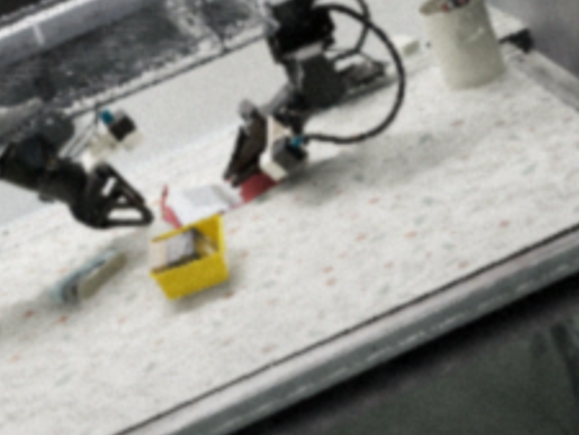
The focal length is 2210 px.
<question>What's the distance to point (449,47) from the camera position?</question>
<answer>298 centimetres</answer>
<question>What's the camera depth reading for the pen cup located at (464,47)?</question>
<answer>298 centimetres</answer>
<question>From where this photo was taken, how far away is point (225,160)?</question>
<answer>310 centimetres</answer>
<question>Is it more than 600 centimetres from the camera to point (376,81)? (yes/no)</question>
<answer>No</answer>
